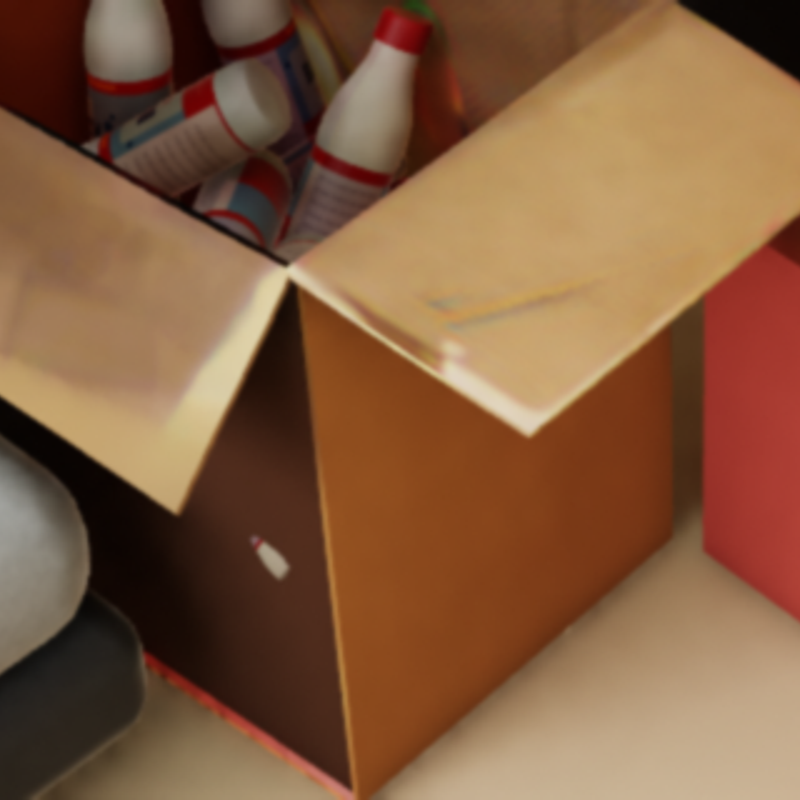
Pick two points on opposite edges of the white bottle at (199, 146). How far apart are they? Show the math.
Physical size ≈ 3.9 cm
Endpoints: (172, 97), (215, 174)
Size in the image = √((215 - 172)² + (174 - 97)²) = 88 px
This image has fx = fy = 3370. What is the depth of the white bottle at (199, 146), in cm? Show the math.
Depth = focal length · physical size / size in the image = 3370 · 3.9 / 88 = 149.4 cm
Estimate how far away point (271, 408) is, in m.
1.37
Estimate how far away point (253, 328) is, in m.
1.30
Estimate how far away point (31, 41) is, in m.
1.52
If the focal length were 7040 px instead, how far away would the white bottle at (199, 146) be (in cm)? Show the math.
Depth = focal length · physical size / size in the image = 7040 · 3.9 / 88 = 312.0 cm
